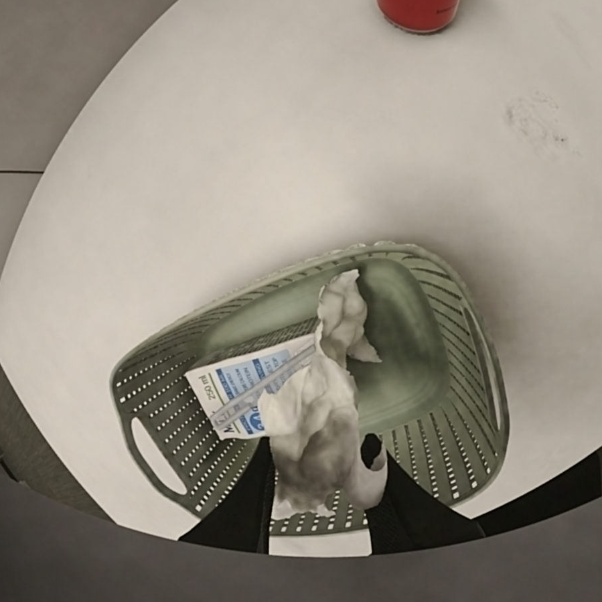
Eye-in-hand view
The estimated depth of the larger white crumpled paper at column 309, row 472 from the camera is eleven centimetres.
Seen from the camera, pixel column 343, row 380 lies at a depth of eleven centimetres.
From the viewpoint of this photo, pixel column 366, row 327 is twenty-one centimetres away.
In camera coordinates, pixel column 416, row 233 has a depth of twenty centimetres.
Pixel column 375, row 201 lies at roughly twenty centimetres from the camera.
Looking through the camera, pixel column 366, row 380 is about twenty-two centimetres away.
